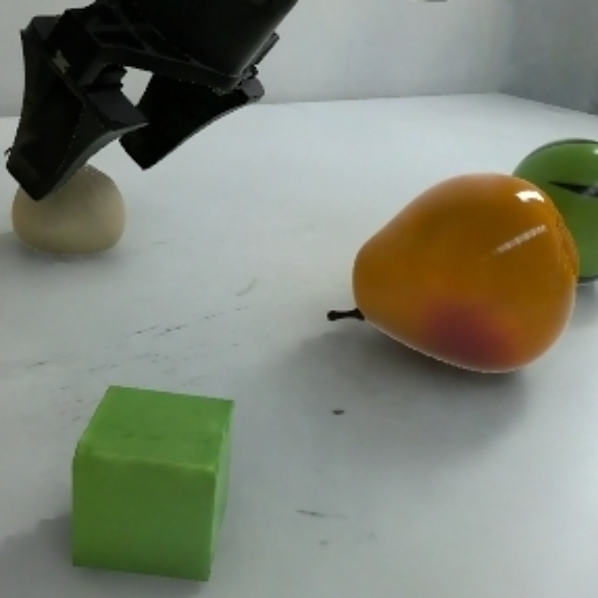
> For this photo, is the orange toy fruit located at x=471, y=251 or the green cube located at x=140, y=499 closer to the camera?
green cube
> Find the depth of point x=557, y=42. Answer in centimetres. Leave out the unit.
127.7
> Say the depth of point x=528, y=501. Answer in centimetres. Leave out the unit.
26.7
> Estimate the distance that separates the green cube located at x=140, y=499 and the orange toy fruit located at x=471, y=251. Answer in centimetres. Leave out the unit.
15.6
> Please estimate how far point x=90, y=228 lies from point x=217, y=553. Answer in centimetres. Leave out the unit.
21.9
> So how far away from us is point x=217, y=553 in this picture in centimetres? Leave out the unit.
23.0
